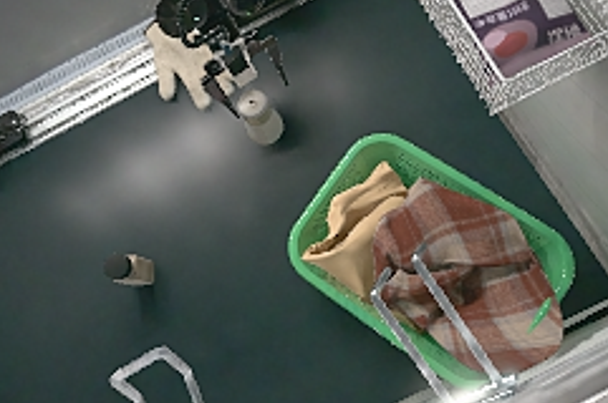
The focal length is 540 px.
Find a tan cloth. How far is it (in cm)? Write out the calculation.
Pixel: (387, 192)
Opposite edges: (338, 281), (395, 172)
Size in pixels = sqrt((395 - 338)^2 + (281 - 172)^2) = 123 px
Physical size ≈ 20.4 cm
Distance from the camera = focal length * physical size / size in pixels = 540 * 20.4 / 123 = 89.6 cm
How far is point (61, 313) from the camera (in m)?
0.975
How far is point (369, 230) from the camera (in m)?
0.833
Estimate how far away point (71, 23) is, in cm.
110.7
